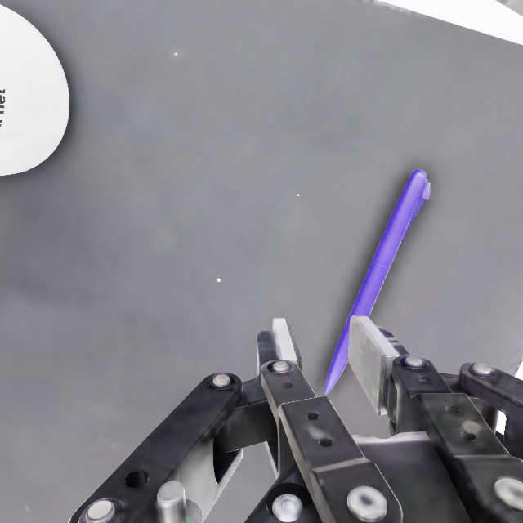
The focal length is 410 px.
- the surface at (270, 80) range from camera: 203 millimeters
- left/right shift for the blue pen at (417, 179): Right: 60 millimeters
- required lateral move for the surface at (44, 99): Left
